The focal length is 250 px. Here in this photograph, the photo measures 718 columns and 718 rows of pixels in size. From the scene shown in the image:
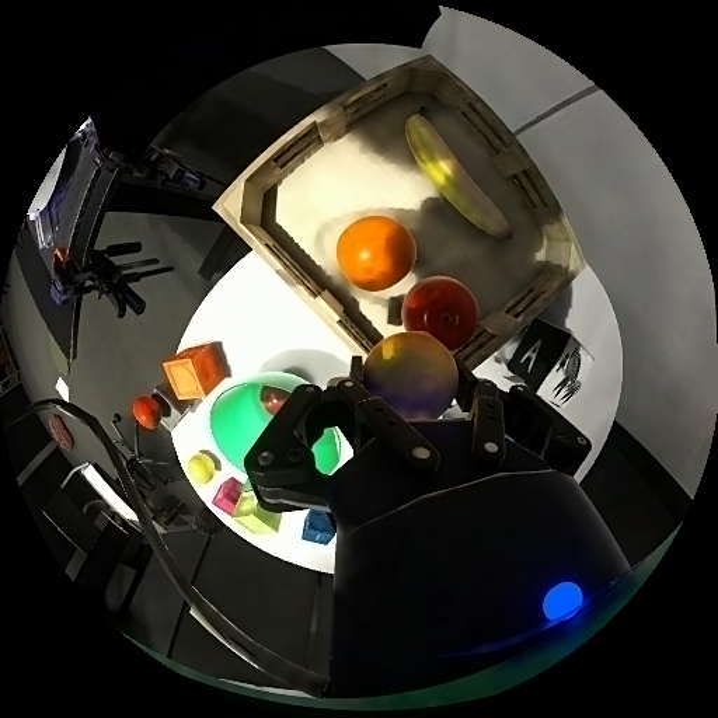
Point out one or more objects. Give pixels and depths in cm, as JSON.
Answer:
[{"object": "orange cube", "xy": [194, 376], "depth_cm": 25.6}, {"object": "yellow banana", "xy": [456, 191], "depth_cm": 19.1}, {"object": "orange fruit", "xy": [377, 260], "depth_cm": 18.5}, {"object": "red tomato", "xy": [441, 309], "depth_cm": 20.1}, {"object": "chair", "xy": [100, 470], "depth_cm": 81.1}]

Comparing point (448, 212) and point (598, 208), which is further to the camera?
point (598, 208)

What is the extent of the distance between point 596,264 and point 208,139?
5.018 feet

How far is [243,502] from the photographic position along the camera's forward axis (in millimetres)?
316

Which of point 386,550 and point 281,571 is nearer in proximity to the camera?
point 386,550

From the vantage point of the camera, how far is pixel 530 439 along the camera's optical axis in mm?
102

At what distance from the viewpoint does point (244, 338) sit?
0.956ft

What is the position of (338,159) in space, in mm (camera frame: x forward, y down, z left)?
(206, -213, 22)

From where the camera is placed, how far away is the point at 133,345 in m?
1.08

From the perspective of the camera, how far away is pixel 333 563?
1.813 ft

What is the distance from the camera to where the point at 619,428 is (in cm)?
54.5

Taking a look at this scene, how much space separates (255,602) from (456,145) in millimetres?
1913

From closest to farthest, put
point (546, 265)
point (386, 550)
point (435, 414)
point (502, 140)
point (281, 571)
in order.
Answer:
point (386, 550) < point (435, 414) < point (502, 140) < point (546, 265) < point (281, 571)

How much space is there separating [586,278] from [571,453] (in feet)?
1.14

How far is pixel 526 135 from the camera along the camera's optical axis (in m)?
0.32

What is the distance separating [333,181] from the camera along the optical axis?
0.22m

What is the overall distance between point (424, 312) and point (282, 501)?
17.7 cm

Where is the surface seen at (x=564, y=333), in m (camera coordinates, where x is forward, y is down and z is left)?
(0.213, -0.029, -0.230)
